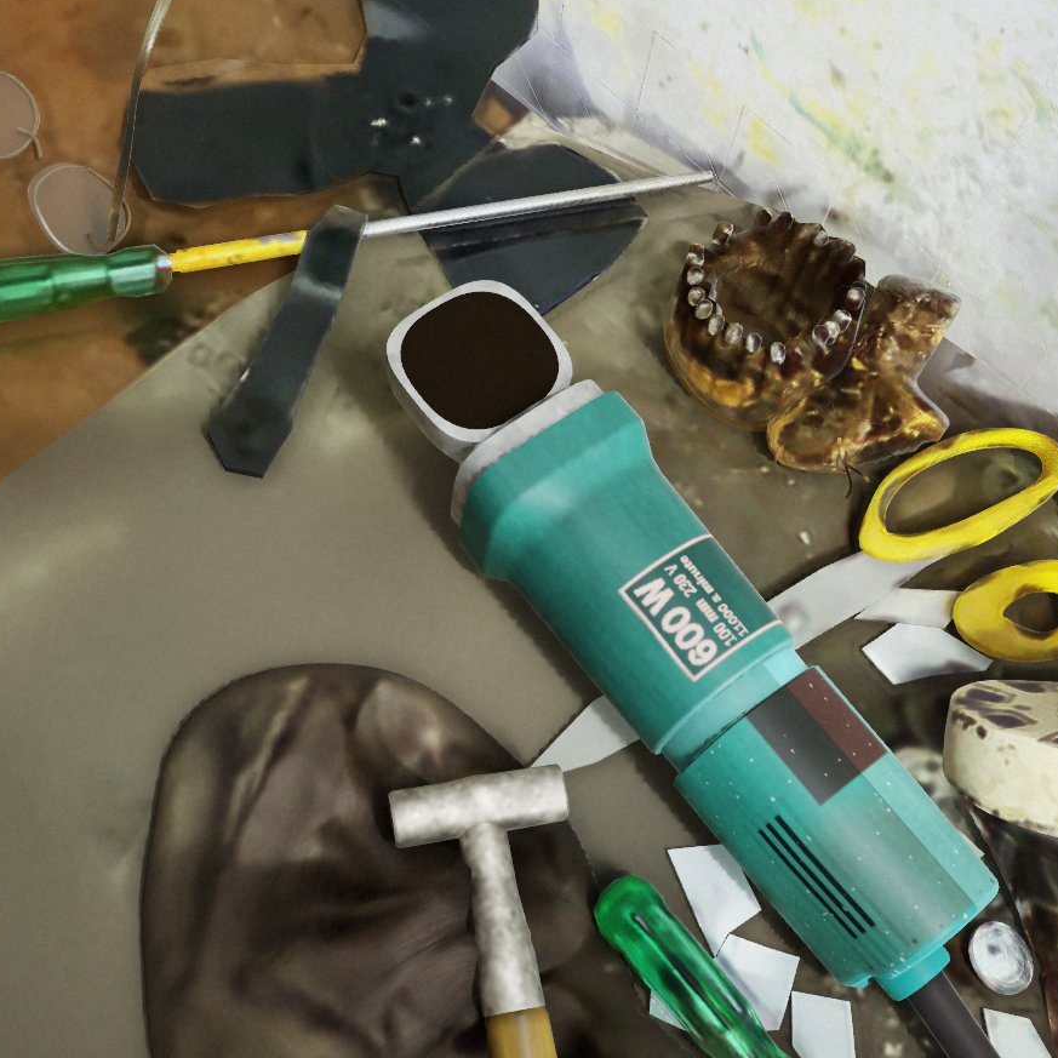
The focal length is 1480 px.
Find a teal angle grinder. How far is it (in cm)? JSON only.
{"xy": [595, 568], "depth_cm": 52.7}
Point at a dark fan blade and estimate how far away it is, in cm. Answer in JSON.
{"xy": [412, 123], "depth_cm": 70.0}
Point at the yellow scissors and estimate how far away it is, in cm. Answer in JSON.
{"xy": [982, 623], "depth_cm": 58.7}
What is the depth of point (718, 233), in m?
0.62
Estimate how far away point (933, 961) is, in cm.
50.6
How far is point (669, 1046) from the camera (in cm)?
51.2
